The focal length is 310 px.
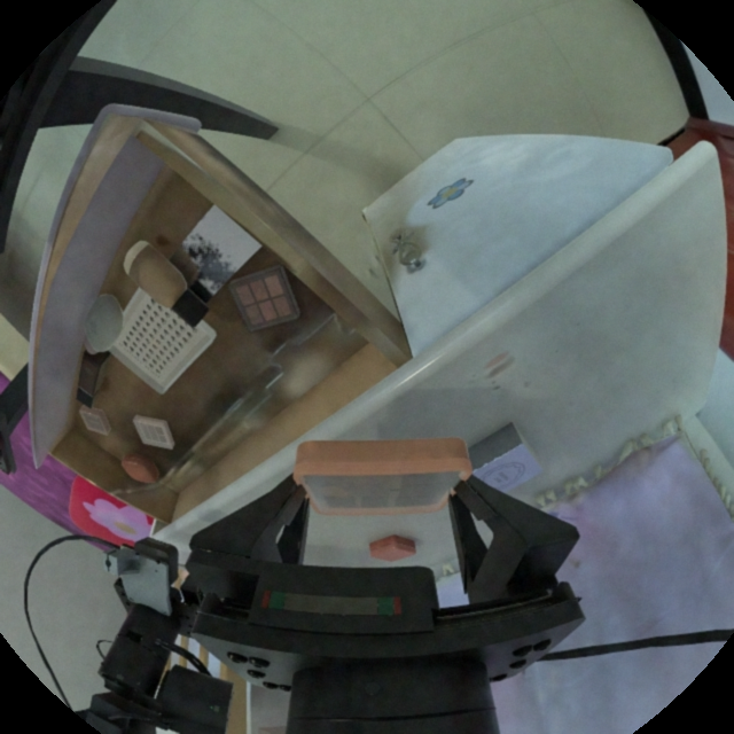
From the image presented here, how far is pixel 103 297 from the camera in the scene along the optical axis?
0.250m

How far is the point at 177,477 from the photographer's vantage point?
49.8 cm

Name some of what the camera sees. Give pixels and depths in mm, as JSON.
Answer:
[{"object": "grey-brown eyeshadow palette", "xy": [267, 297], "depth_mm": 286}, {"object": "pale green lotion bottle", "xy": [98, 318], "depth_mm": 252}, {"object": "beige foundation bottle", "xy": [142, 266], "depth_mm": 217}, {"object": "peach square eyeshadow palette", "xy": [338, 489], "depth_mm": 129}]

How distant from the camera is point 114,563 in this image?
0.172 m

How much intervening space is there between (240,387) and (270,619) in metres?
0.346

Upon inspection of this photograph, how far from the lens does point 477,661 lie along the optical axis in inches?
2.02

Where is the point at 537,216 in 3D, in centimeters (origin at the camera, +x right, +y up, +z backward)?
(13.3, 11.8, -19.9)

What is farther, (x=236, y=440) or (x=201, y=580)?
(x=236, y=440)

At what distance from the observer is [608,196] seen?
153 millimetres

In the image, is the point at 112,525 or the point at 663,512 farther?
the point at 112,525

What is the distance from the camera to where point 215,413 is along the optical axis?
1.299 ft

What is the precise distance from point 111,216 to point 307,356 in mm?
255

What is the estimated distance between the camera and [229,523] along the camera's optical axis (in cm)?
8.5

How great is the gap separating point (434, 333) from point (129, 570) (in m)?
0.337

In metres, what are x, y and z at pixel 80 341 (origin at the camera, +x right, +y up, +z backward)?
(-0.383, 0.034, -0.292)

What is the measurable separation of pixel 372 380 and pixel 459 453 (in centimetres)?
18.2

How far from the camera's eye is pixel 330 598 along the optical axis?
0.197 feet

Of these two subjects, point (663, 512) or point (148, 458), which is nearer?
point (663, 512)
